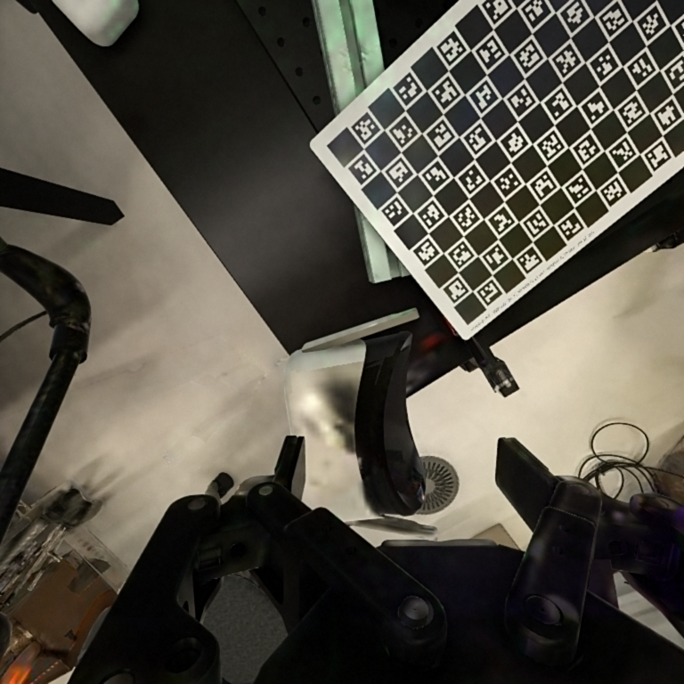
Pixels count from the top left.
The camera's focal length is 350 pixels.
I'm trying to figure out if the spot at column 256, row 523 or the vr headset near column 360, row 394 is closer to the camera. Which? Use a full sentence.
Weighing the spot at column 256, row 523 against the vr headset near column 360, row 394 for camera distance, the nearer is the spot at column 256, row 523.
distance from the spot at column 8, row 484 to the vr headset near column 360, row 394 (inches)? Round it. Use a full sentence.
Measured point to point, the spot at column 8, row 484 and the vr headset near column 360, row 394 are 9 inches apart.
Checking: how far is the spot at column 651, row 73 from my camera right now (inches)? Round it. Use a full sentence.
The spot at column 651, row 73 appears at a camera distance of 10 inches.
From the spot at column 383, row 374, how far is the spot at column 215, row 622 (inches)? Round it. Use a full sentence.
The distance from the spot at column 383, row 374 to the spot at column 215, row 622 is 34 inches.
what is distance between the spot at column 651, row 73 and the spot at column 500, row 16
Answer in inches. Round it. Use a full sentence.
The spot at column 651, row 73 and the spot at column 500, row 16 sit about 5 inches from each other.
